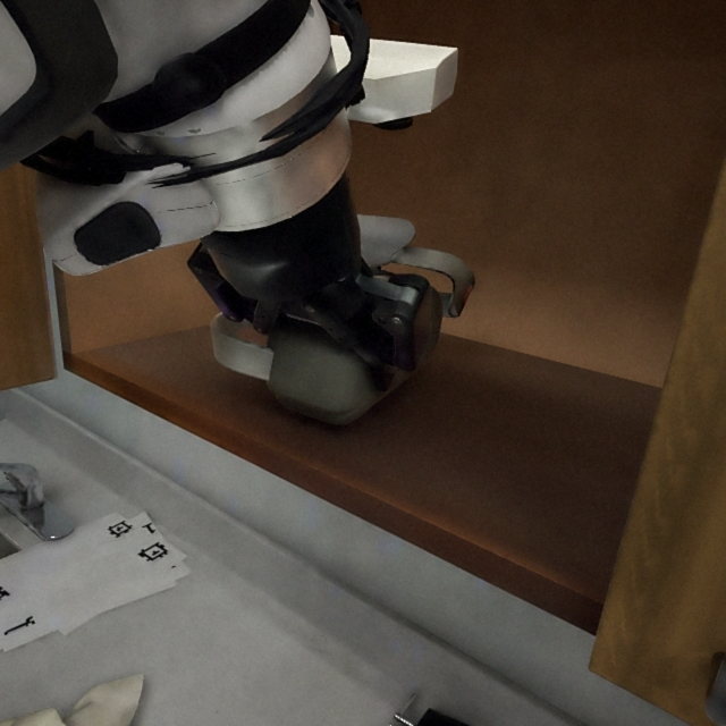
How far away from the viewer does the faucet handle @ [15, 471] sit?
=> about 103.0 centimeters
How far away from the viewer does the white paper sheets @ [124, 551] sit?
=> about 100.2 centimeters
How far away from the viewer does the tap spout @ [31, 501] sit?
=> about 106.8 centimeters
